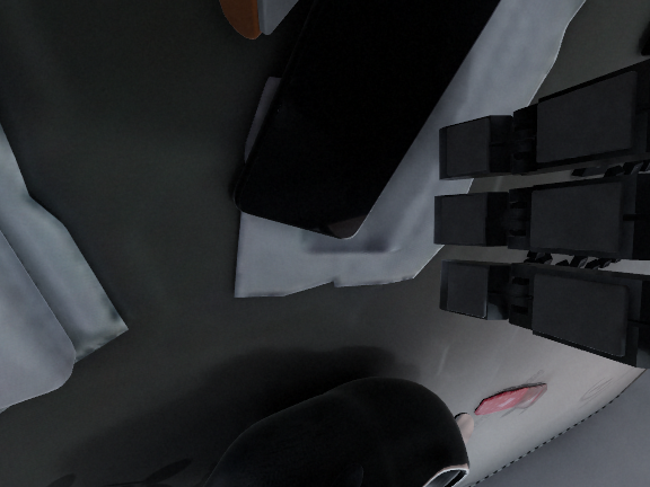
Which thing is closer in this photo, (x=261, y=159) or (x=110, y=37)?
(x=110, y=37)

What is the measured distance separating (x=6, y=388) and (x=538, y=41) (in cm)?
34.1

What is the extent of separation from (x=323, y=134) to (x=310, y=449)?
197mm

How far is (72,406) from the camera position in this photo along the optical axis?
0.20 metres

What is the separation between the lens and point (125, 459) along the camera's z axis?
25.4 centimetres

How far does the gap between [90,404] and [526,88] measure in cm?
35.5

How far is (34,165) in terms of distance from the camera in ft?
0.40

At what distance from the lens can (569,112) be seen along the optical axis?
13.0 cm

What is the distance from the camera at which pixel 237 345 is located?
0.23m

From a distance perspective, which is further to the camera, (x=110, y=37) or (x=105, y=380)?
(x=105, y=380)

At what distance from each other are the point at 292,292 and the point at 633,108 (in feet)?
0.62

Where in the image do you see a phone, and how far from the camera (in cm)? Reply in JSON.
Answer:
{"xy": [385, 85], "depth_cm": 15.5}

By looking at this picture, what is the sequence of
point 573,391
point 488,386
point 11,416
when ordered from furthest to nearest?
point 573,391, point 488,386, point 11,416

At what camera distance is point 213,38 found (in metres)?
0.12

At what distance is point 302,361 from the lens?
0.910 ft

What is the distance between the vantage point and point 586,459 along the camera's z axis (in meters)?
1.18

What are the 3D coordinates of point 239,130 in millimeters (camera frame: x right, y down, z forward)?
(-42, -55, 148)

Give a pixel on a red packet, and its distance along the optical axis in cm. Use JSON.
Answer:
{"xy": [499, 401], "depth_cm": 58.4}

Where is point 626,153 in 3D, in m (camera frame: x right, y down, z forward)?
(0.108, -0.032, 0.116)
